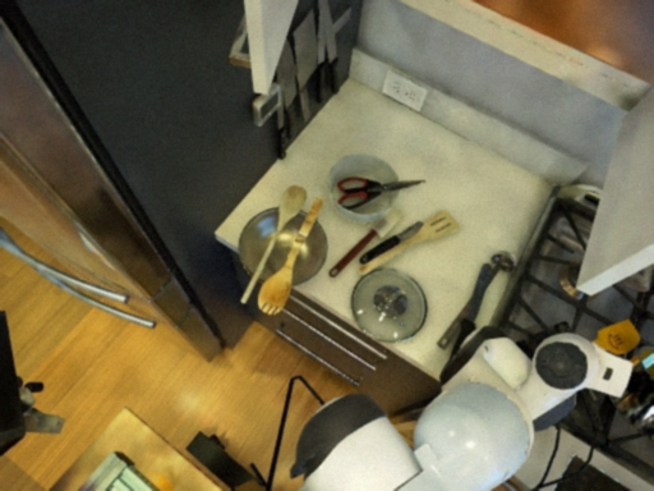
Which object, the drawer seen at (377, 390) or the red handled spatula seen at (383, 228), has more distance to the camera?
the drawer
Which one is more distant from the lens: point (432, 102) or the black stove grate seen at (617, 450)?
point (432, 102)
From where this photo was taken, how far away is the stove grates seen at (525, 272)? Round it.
1.01 meters
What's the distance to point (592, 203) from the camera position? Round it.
1.10 meters
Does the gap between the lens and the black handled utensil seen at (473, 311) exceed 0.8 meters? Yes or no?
yes
